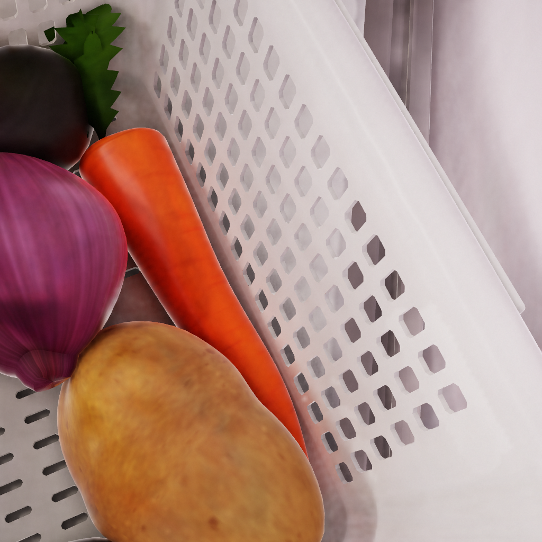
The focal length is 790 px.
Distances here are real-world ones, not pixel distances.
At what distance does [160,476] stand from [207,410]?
0.068ft

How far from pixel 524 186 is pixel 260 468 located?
113mm

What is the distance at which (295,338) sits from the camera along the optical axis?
0.25 m

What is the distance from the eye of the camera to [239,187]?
0.26 meters

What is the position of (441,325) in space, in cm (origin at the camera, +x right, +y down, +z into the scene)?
(4.0, 1.3, 18.3)

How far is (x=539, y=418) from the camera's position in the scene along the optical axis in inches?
6.57

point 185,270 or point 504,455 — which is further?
point 185,270

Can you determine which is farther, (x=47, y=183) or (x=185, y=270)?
(x=185, y=270)

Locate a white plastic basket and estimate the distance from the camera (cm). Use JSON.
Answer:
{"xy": [403, 493], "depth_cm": 21.6}

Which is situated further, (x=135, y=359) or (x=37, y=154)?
(x=37, y=154)

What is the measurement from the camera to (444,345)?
0.603ft

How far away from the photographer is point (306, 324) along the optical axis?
24.0cm

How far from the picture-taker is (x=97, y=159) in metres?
0.27

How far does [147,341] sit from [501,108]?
0.462ft

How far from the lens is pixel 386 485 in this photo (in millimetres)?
223

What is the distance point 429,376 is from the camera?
0.630 feet

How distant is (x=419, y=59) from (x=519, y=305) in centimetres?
19.9

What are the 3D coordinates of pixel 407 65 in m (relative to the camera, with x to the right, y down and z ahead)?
(0.062, -0.093, 0.358)
